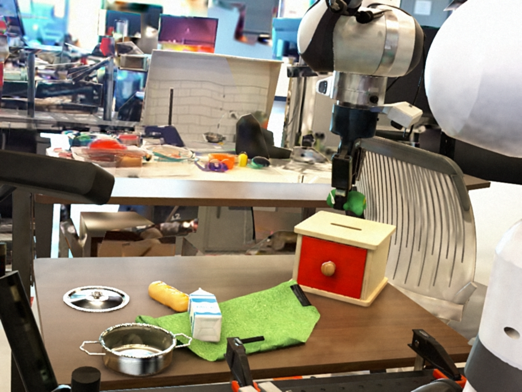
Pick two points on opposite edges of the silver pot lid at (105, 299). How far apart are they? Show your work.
Real span ≈ 9.9 cm
Edge pixels: (63, 299), (129, 299)
Apparent span = 129 − 63 = 66 px
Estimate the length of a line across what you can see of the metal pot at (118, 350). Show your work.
Real span ≈ 11.4 cm
Edge pixels: (80, 349), (172, 349)
Apparent span = 172 − 80 = 92 px
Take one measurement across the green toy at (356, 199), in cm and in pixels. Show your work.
Real span ≈ 3.5 cm
Edge pixels: (352, 211), (360, 192)
Apparent span = √((360 − 352)² + (211 − 192)²) = 21 px
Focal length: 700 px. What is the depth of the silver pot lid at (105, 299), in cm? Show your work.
Distance = focal length × real span ÷ apparent span = 700 × 9.9 ÷ 66 = 105.0 cm
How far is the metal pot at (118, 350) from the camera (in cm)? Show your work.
Distance = focal length × real span ÷ apparent span = 700 × 11.4 ÷ 92 = 86.7 cm
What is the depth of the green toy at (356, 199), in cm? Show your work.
Distance = focal length × real span ÷ apparent span = 700 × 3.5 ÷ 21 = 116.7 cm
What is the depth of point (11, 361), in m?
1.133
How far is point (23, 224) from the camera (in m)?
1.216
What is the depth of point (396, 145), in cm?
162.7
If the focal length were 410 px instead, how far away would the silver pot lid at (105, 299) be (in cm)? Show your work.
Distance = focal length × real span ÷ apparent span = 410 × 9.9 ÷ 66 = 61.5 cm
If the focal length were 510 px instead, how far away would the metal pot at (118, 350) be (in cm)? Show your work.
Distance = focal length × real span ÷ apparent span = 510 × 11.4 ÷ 92 = 63.2 cm
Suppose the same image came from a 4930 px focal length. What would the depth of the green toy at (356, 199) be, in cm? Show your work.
Distance = focal length × real span ÷ apparent span = 4930 × 3.5 ÷ 21 = 821.7 cm
